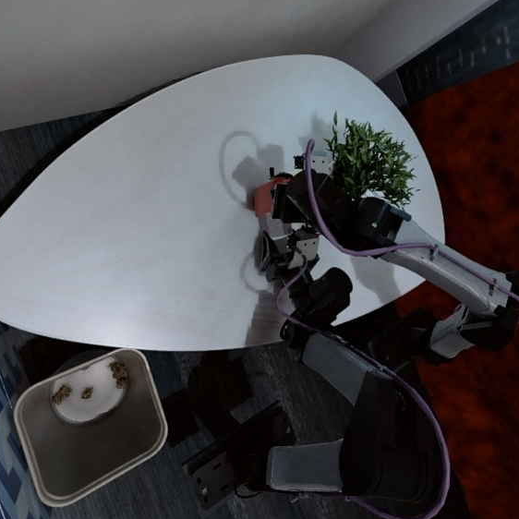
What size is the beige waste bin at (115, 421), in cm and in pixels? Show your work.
True size ≈ 25.5 cm
Edges: (69, 358), (109, 480)
Size in the image = √((109 - 69)² + (480 - 358)²) = 128 px
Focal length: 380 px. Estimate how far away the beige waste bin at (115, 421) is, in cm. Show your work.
Distance = focal length × true size / size in the image = 380 × 25.5 / 128 = 75.7 cm
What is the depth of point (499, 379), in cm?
117.9
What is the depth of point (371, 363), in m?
0.531
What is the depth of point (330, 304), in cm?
65.1
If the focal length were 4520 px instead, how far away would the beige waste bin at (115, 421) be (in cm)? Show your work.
Distance = focal length × true size / size in the image = 4520 × 25.5 / 128 = 900.5 cm
